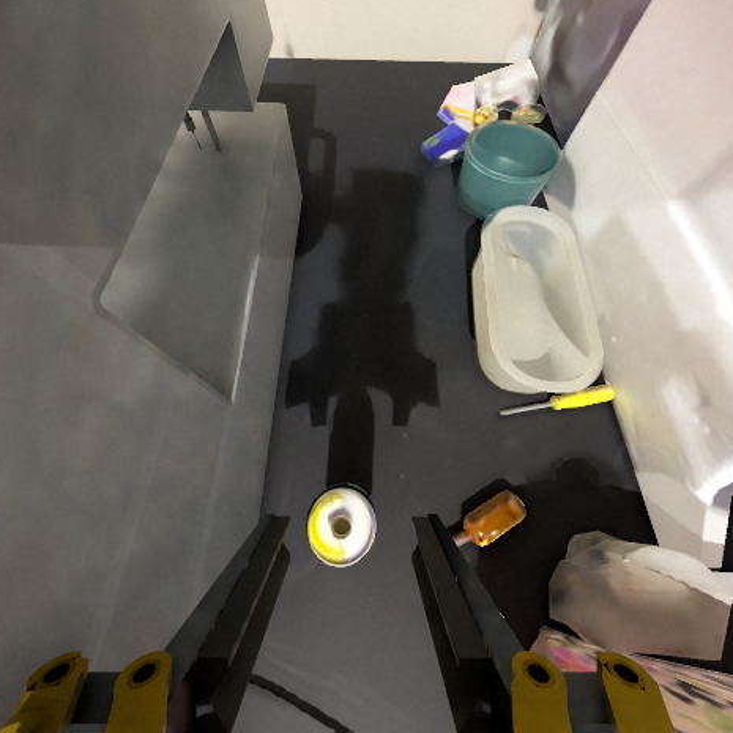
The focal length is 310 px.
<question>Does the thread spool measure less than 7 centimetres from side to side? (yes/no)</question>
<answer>yes</answer>
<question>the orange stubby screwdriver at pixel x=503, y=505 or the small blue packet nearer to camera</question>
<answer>the orange stubby screwdriver</answer>
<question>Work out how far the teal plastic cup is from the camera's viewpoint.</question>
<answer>about 38.6 centimetres</answer>
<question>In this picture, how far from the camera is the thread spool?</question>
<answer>about 13.7 centimetres</answer>
